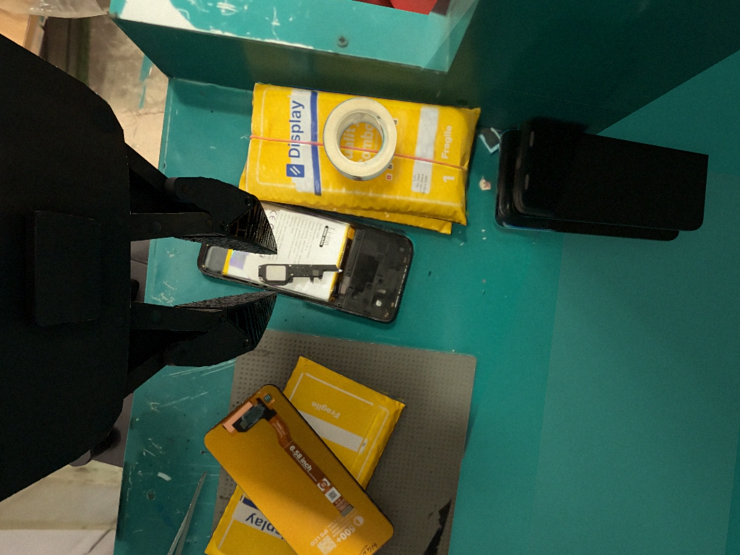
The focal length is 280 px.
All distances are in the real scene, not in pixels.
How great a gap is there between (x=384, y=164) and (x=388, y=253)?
0.071 metres

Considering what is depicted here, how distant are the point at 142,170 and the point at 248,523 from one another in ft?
0.867

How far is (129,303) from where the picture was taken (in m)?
0.070

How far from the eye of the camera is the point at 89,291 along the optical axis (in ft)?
0.192

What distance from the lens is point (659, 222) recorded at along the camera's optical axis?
223 millimetres

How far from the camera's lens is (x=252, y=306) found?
152 millimetres

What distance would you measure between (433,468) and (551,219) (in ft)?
0.739

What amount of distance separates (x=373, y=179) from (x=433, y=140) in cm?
5.1

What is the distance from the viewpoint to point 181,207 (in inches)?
4.40

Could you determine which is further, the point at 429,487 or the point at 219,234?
the point at 429,487

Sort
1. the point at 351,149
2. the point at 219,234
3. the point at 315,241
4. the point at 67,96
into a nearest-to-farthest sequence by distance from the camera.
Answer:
1. the point at 67,96
2. the point at 219,234
3. the point at 351,149
4. the point at 315,241

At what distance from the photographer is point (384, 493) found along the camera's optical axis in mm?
234

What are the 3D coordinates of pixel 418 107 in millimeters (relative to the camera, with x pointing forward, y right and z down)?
(208, 35, -125)

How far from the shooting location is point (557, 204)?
0.219 meters

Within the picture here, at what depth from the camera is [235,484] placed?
0.749ft

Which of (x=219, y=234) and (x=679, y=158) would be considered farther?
(x=679, y=158)

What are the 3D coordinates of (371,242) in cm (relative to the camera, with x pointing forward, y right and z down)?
(23.2, 0.1, -2.9)
